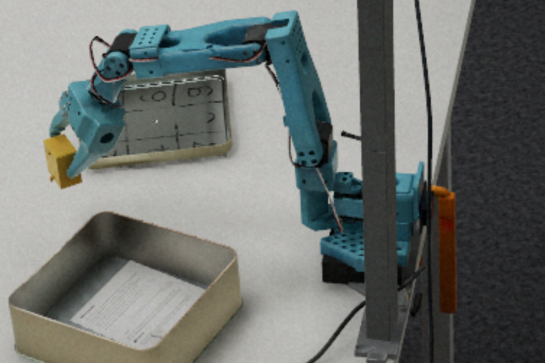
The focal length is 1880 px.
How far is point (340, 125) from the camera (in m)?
2.096
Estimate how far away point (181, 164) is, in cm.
206.7
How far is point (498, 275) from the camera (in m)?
3.026
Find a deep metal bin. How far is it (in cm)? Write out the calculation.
Pixel: (117, 233)
Edges: (34, 272), (218, 334)
Apparent size = sqrt((218 - 34)^2 + (334 - 272)^2) = 194 px
True size ≈ 19.0 cm
Distance = focal length * true size / apparent size = 1880 * 19.0 / 194 = 184.1 cm
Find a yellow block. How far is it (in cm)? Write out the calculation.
Pixel: (64, 154)
Edges: (57, 136), (67, 187)
Apparent size = sqrt((67 - 57)^2 + (187 - 136)^2) = 52 px
True size ≈ 5.5 cm
Distance = focal length * true size / apparent size = 1880 * 5.5 / 52 = 198.8 cm
